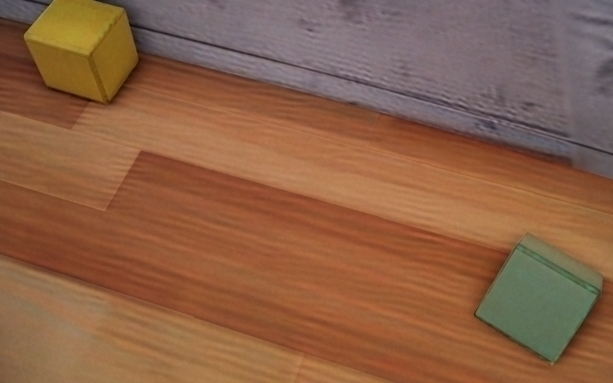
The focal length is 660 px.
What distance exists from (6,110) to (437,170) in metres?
0.176

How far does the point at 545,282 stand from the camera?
211mm

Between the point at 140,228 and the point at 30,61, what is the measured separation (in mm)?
103

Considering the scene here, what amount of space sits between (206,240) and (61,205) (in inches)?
2.24

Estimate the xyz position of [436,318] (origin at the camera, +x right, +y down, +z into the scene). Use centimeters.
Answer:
(4.3, 4.2, 22.1)

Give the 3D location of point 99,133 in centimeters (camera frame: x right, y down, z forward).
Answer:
(-8.3, -2.3, 26.5)

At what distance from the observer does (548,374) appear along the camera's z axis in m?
0.211

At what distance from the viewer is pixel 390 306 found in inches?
8.81

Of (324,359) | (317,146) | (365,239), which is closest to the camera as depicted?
(324,359)

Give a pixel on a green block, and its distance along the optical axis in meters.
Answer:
[540, 319], 0.212 meters

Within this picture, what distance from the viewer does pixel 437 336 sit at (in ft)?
0.714

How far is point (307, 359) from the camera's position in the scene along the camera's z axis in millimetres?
213

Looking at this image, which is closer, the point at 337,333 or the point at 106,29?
the point at 337,333

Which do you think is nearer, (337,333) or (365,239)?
(337,333)

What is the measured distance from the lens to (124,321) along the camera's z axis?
220 mm

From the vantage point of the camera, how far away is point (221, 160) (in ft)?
0.847

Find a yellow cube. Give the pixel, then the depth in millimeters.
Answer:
(96,34), 255 millimeters

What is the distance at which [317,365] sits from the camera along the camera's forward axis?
0.696 feet
